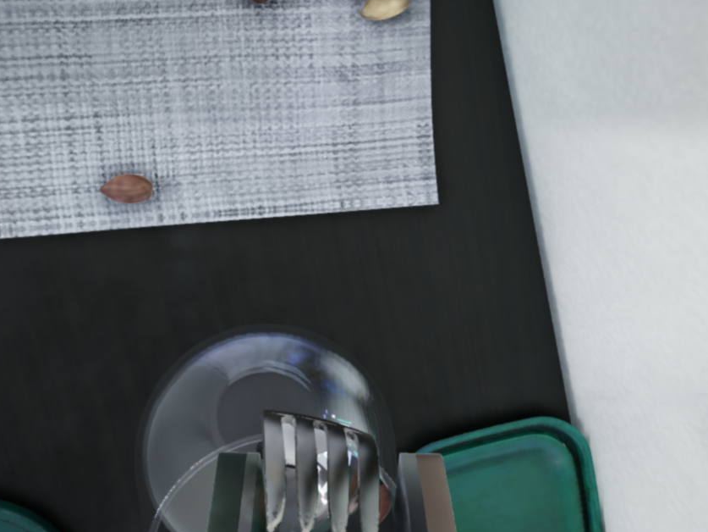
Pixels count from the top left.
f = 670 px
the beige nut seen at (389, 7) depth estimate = 255mm
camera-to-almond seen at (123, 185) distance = 244mm
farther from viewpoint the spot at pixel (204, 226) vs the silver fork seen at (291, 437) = the spot at pixel (204, 226)
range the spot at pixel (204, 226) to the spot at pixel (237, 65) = 62mm
